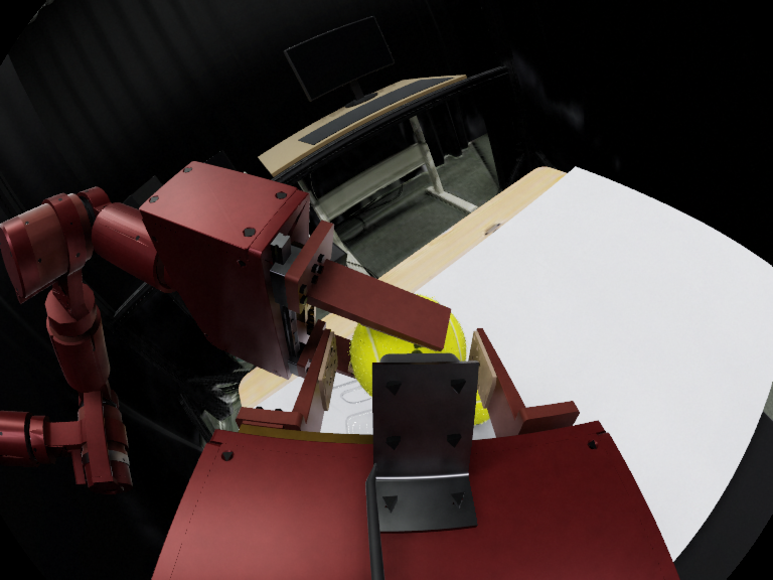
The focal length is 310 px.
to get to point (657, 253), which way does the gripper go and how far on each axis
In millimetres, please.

Right: 393 mm / up: 6 mm / forward: 182 mm.

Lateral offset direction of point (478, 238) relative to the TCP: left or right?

Right.

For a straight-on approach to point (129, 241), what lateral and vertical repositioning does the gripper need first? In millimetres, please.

Left: 181 mm / up: 65 mm.

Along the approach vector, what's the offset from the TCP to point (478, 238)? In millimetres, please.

About 375 mm.

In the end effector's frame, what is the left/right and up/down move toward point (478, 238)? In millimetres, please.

Right: 154 mm / down: 47 mm.

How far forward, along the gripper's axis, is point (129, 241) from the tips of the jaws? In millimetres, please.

About 13 mm.

